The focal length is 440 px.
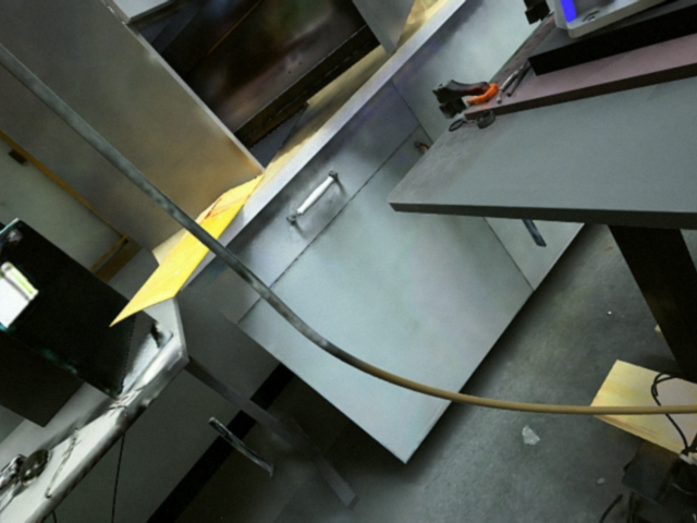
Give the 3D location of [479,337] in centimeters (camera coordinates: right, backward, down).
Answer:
(36.1, -120.2, 20.8)

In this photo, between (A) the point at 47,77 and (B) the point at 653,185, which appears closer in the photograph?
(B) the point at 653,185

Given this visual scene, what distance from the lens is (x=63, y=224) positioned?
152.5 centimetres

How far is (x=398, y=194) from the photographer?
1.860 feet

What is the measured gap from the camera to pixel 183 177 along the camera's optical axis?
99.5cm

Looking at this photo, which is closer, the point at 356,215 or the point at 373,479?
the point at 356,215

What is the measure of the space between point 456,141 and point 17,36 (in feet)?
2.815

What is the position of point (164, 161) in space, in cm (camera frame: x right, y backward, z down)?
(-39.9, -97.7, -21.7)

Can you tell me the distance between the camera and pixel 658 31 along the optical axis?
0.389 metres

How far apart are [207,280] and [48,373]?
778 millimetres

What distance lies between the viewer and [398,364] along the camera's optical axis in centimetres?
108.9

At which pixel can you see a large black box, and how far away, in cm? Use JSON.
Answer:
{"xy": [46, 317], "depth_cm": 94.5}

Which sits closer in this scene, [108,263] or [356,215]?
[356,215]

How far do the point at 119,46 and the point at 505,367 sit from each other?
1.232 metres

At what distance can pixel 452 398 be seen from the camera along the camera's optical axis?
317mm

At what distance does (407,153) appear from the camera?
3.308 ft

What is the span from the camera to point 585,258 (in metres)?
1.386

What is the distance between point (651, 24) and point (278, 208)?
25.95 inches
